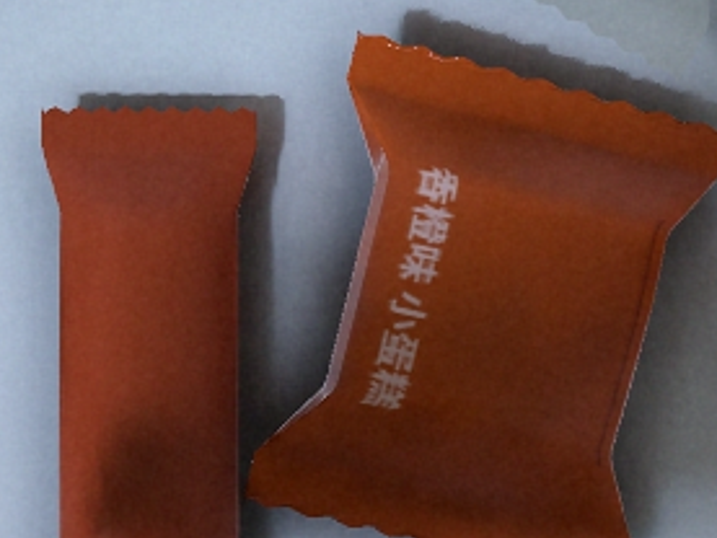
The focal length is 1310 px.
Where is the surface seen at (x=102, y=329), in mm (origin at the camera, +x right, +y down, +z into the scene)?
(-35, 8, 174)

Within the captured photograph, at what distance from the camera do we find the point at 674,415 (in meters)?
0.19

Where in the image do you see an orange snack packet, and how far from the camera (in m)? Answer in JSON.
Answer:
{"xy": [542, 316], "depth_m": 0.170}

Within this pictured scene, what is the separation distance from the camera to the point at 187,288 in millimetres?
176

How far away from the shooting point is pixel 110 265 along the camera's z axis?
17.5 cm

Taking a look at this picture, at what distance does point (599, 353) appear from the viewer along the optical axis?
0.563 ft

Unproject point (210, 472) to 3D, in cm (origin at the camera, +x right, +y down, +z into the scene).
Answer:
(-2.0, 2.7, 17.4)

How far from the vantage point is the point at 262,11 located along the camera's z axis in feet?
0.63

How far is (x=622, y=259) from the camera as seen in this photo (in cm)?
17.3

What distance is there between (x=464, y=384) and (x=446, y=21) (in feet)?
0.18

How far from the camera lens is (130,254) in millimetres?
175

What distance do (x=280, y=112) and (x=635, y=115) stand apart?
49 millimetres

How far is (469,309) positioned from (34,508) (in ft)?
0.22

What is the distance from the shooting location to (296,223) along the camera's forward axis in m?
0.19
